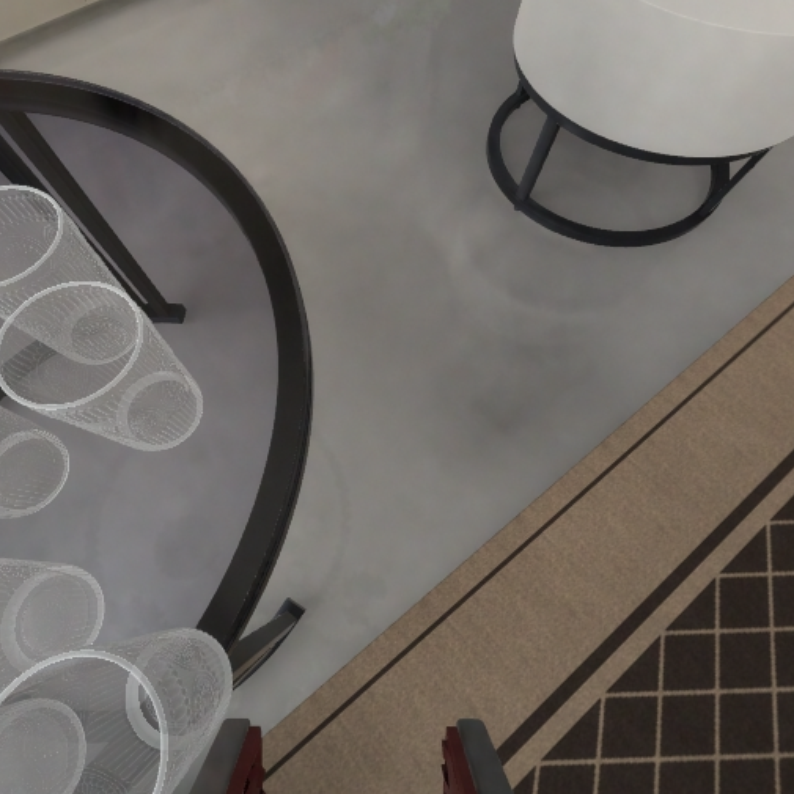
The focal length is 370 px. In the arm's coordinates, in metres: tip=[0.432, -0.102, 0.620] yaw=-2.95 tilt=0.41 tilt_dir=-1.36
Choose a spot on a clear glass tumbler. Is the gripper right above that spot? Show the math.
Clear glass tumbler: at (76, 741)
Going straight down, the gripper lands at: (363, 585)
Error right in the picture ≈ -0.144 m
Error up in the picture ≈ -0.048 m
Picture right, in the arm's axes = (cos(yaw), sin(yaw)) = (cos(-2.95), sin(-2.95)) = (-0.982, -0.190)
Picture up, in the arm's axes = (-sin(yaw), cos(yaw)) = (0.190, -0.982)
Move = error right · picture right + error up · picture up = -0.144 · (-0.982, -0.190) + (-0.048) · (0.190, -0.982) = (0.132, 0.074) m
New position = tip + move = (0.432, -0.102) + (0.132, 0.074) = (0.564, -0.028) m
Length of the move = √(0.132² + 0.074²) = 0.151 m
Lined up (within 0.02 m)? 0.151 ≥ 0.02, so no
